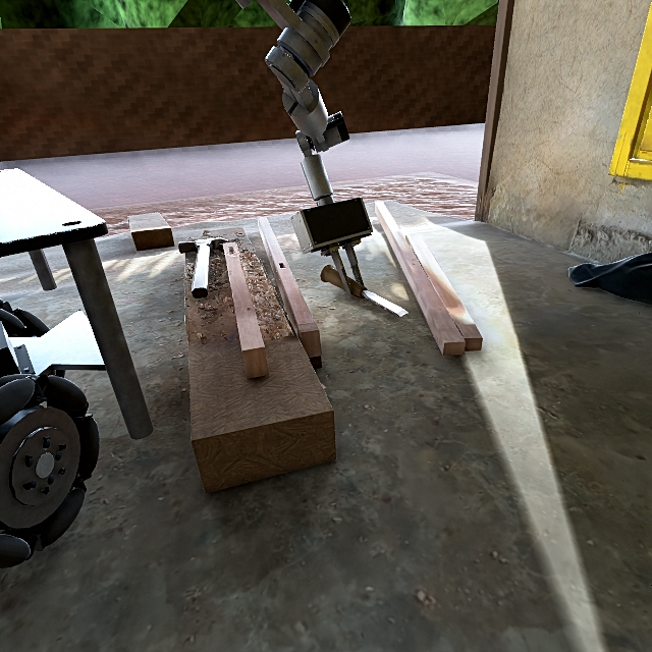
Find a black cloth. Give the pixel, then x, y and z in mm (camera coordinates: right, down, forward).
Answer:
(636, 273), at (646, -109, 875)

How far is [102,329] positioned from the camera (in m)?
0.310

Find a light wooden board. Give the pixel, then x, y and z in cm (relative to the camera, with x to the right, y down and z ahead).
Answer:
[442,321], at (21.7, -0.9, 78.2)

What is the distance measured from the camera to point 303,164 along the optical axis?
84.3 centimetres

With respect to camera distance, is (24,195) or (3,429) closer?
(3,429)

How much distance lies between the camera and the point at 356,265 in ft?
2.874

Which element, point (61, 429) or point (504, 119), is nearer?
point (61, 429)

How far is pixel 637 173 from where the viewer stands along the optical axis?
3.092 feet

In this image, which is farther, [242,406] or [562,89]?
[562,89]

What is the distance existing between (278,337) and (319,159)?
15.96 inches

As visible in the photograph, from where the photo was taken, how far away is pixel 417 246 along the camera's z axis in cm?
118.5

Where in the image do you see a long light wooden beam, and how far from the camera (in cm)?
(297, 317), 70.8 cm

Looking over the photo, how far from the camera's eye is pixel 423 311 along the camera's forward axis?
870mm

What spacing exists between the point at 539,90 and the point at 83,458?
1.393 m

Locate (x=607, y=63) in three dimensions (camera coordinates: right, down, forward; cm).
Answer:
(66.5, -62.0, 99.2)

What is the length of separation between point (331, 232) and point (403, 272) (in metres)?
0.314

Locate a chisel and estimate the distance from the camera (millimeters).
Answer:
(371, 295), 842 millimeters

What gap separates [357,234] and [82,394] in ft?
1.935

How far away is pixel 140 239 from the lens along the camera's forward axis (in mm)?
1430

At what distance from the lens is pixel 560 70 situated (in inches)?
43.76

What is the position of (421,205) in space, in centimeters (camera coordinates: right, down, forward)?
(51.4, -65.1, 226.6)
